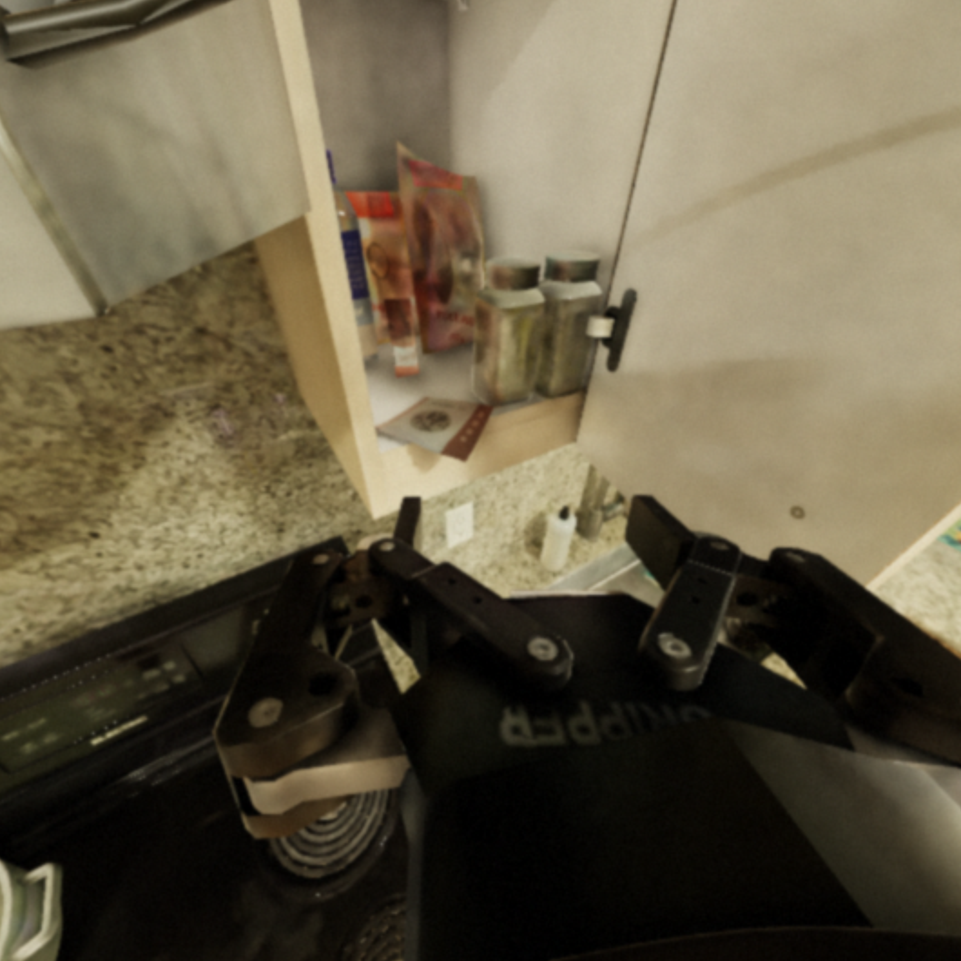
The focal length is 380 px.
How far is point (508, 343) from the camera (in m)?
0.32
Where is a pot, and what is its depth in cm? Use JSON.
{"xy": [35, 893], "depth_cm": 48.5}
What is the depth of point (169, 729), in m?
0.62
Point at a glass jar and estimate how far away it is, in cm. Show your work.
Position in the image: (495, 385)
Opposite edges: (504, 405), (511, 290)
Span in pixels = sqrt((511 - 504)^2 + (405 - 290)^2) = 115 px
True span ≈ 9.6 cm
Depth = focal length * true span / span in pixels = 380 * 9.6 / 115 = 31.7 cm
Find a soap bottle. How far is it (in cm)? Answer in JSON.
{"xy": [555, 541], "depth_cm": 93.2}
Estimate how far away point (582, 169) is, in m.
0.31
